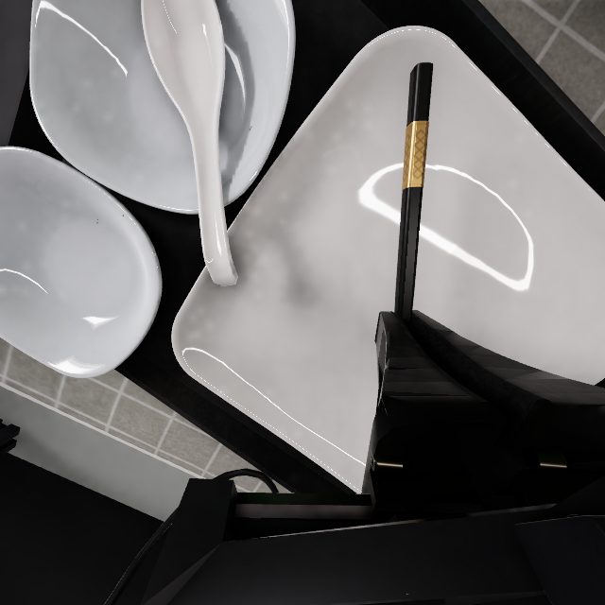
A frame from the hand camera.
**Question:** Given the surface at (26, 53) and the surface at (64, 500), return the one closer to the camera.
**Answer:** the surface at (26, 53)

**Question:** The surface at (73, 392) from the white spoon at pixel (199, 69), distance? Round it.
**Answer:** ~26cm

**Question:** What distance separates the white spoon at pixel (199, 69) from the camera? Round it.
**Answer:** ~13cm

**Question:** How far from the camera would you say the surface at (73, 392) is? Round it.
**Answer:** ~21cm

